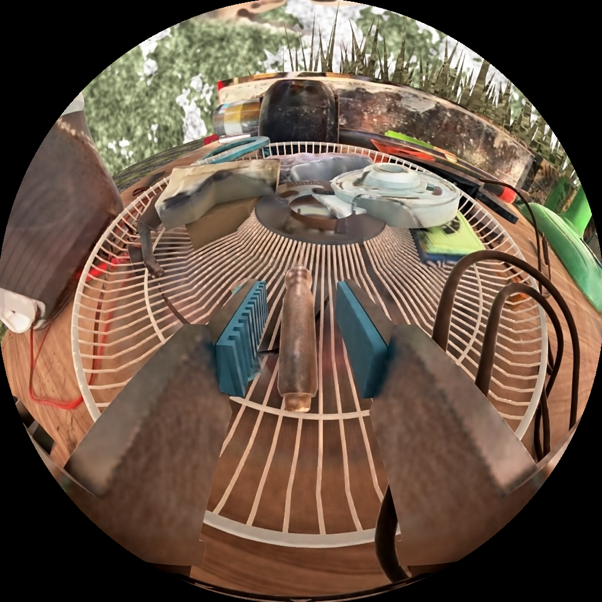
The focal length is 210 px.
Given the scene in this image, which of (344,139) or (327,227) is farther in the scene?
(344,139)

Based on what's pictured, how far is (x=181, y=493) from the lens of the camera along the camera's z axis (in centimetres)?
1.8

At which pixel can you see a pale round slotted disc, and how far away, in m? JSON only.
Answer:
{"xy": [387, 191], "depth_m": 0.128}

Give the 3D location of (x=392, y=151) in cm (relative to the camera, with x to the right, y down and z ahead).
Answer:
(13.8, -22.5, 23.8)

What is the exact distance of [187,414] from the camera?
27mm

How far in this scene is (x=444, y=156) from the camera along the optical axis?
0.284 meters

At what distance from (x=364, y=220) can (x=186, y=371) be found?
126 millimetres

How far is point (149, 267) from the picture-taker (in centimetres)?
11.2

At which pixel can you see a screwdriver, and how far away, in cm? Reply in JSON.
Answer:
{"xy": [300, 324], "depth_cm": 8.2}

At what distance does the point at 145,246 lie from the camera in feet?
0.367

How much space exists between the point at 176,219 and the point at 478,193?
0.284m

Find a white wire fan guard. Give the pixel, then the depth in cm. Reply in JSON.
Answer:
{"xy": [321, 230], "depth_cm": 11.2}

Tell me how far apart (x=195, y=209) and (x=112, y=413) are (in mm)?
120

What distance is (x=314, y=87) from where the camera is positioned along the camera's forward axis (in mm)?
188

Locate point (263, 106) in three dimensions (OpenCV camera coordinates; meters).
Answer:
(-0.059, -0.304, 0.222)

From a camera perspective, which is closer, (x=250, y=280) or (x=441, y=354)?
(x=441, y=354)

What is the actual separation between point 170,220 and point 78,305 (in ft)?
0.244

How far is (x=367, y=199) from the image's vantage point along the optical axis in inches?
4.71

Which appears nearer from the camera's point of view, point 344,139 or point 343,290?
point 343,290

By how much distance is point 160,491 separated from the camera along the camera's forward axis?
0.047ft
